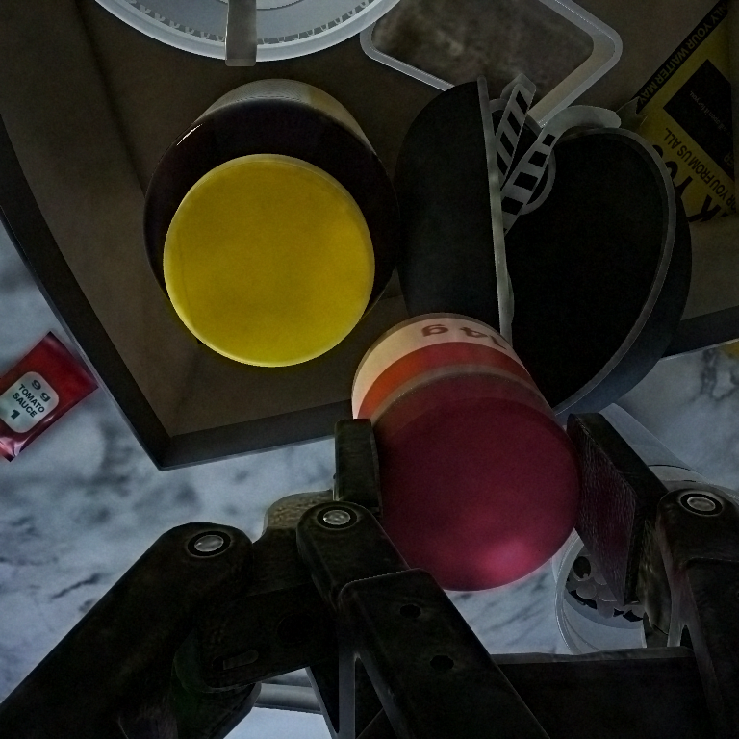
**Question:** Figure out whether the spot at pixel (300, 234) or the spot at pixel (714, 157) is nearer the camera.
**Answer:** spot at pixel (300, 234)

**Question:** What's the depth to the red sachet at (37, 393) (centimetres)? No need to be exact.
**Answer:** 39

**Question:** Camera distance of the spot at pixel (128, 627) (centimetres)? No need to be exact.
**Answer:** 10

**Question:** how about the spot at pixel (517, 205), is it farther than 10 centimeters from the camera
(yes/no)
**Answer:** Yes.

